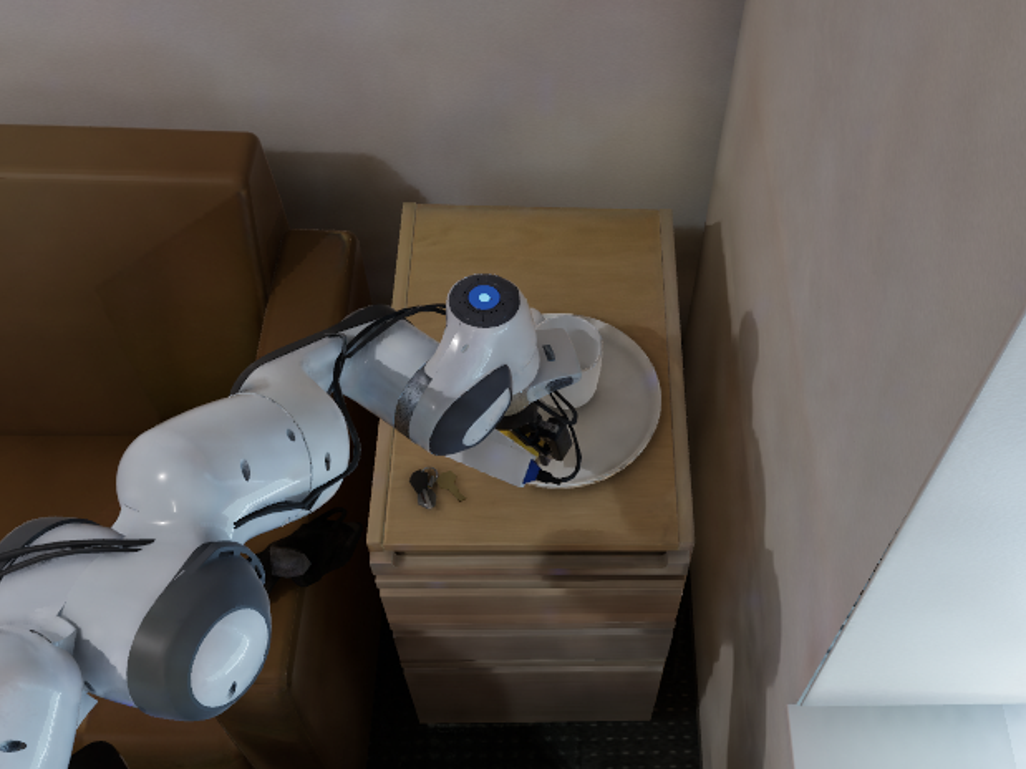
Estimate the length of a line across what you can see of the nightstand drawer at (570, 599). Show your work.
Real size: about 38.2 cm
Edges: (381, 599), (679, 599)
Size in pixels = 679 - 381 = 298 px
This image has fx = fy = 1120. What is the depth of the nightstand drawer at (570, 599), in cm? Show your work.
Depth = focal length * real size / size in pixels = 1120 * 38.2 / 298 = 143.6 cm
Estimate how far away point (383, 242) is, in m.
1.980
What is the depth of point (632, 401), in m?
1.466
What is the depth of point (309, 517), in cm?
139.6
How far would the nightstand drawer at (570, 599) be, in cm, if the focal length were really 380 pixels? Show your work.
Depth = focal length * real size / size in pixels = 380 * 38.2 / 298 = 48.7 cm
